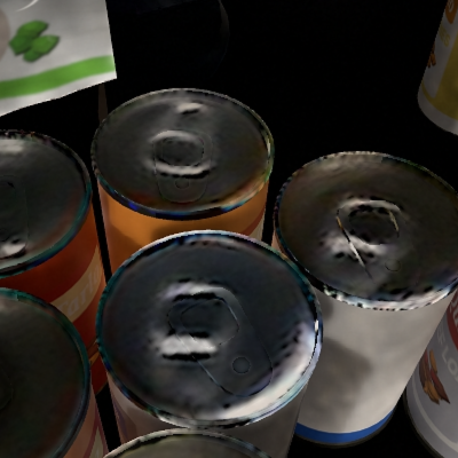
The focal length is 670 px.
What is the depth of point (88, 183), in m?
0.18
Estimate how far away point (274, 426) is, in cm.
15.3
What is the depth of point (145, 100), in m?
0.21
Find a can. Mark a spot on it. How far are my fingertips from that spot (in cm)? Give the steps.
Where the fingertips would meet: pixel (184, 415), depth ≈ 7.1 cm
Can: pixel (194, 355), depth ≈ 15.2 cm
Ahead = object depth - fingertip depth = 15.2 - 7.1 = 8.1 cm
Right of the fingertips ≈ 0.0 cm
Down from the fingertips ≈ 0.9 cm
Total distance = √(ahead² + right² + down²) = √(8.1² + 0.0² + 0.9²) = 8.1 cm
